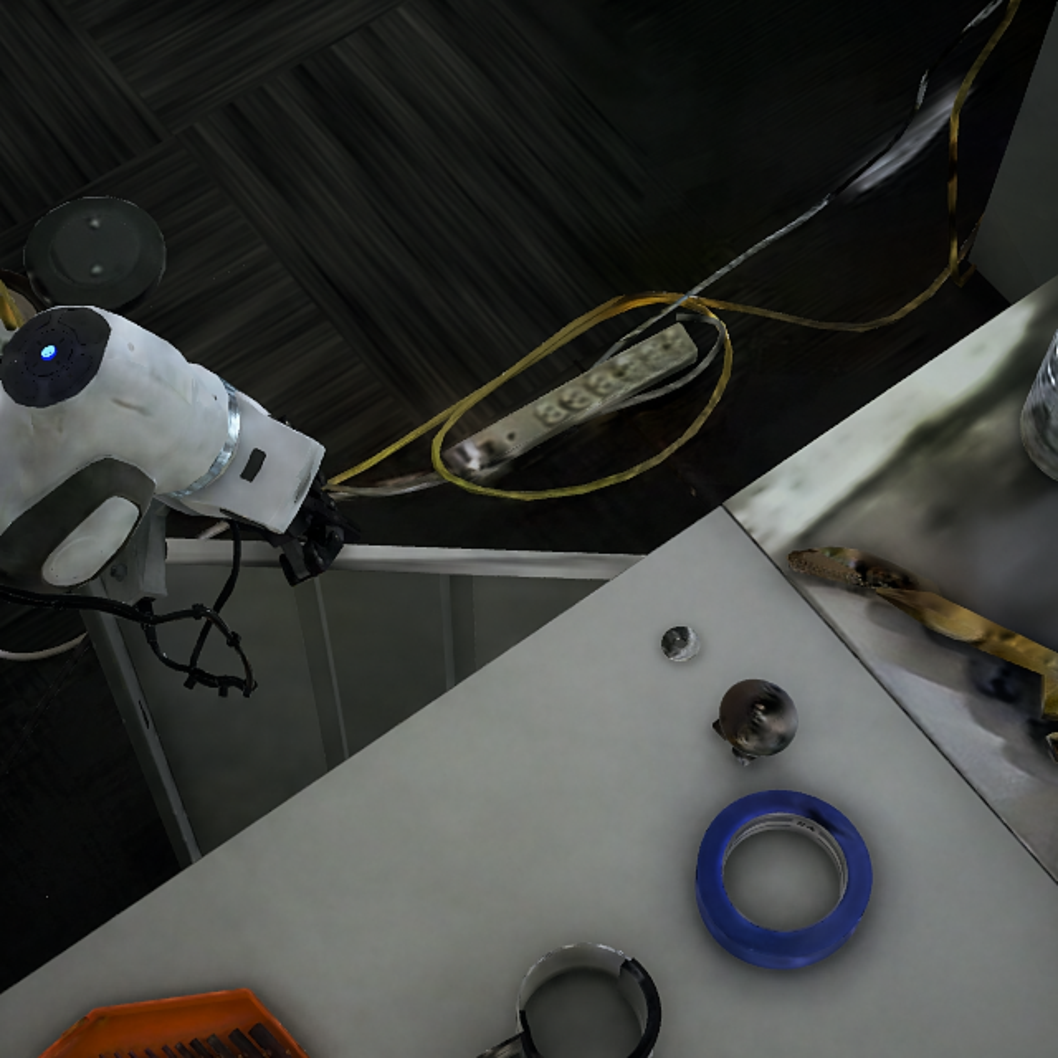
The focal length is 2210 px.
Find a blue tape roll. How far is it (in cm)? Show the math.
Position in the image: (809, 946)
Endpoints: (694, 879), (872, 879)
Span in the image = 872 - 694 = 178 px
Actual span ~ 11.2 cm
Depth = focal length * actual span / span in the image = 2210 * 11.2 / 178 = 139.1 cm
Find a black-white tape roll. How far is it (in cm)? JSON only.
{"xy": [609, 959], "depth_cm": 135.0}
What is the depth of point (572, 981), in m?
1.38
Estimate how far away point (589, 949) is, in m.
1.34
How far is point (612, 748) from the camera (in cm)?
145.2
